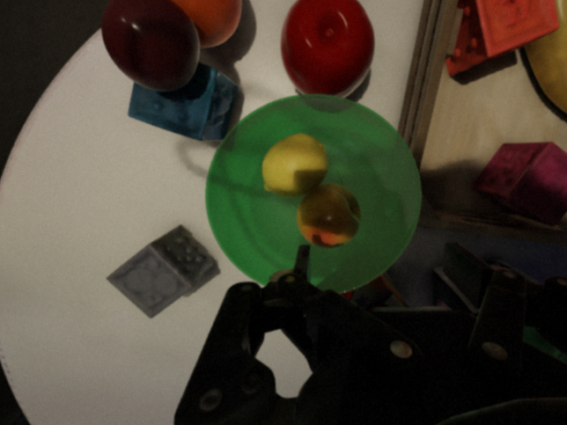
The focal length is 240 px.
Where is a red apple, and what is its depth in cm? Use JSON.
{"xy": [309, 40], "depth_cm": 15.9}
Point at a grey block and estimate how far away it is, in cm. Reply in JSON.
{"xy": [173, 252], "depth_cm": 22.9}
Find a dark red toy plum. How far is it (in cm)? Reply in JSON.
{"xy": [147, 18], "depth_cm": 13.2}
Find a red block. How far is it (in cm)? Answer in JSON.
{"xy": [520, 12], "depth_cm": 17.5}
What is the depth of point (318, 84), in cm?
17.9
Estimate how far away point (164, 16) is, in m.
0.136
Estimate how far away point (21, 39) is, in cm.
112.9
